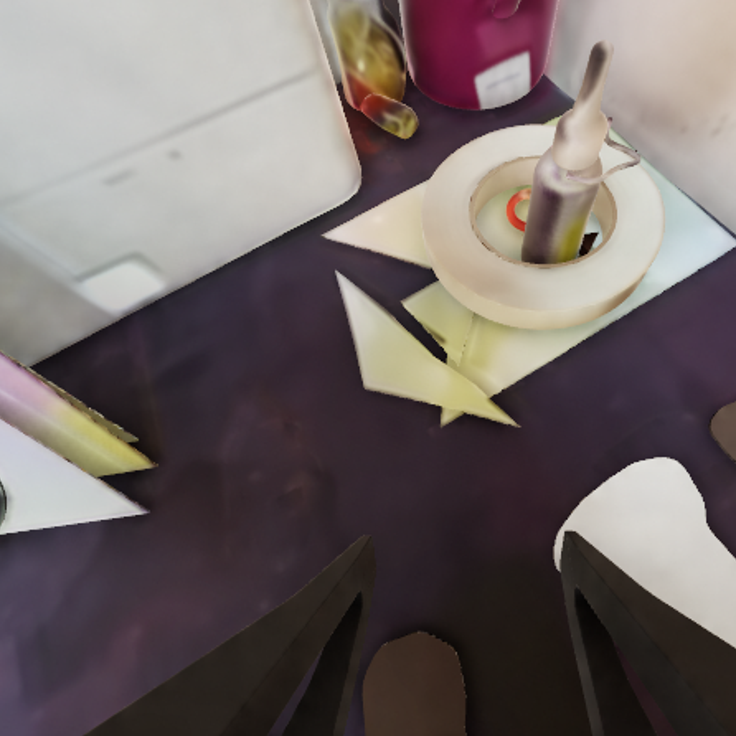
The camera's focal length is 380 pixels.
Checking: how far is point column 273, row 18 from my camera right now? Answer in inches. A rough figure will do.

8

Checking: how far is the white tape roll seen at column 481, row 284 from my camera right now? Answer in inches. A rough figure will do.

8

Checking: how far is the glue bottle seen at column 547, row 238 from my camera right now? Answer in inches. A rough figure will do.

7

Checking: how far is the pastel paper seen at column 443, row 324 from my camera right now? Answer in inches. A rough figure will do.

9

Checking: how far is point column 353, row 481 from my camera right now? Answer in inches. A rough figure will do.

8

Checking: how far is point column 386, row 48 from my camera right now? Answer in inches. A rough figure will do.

11

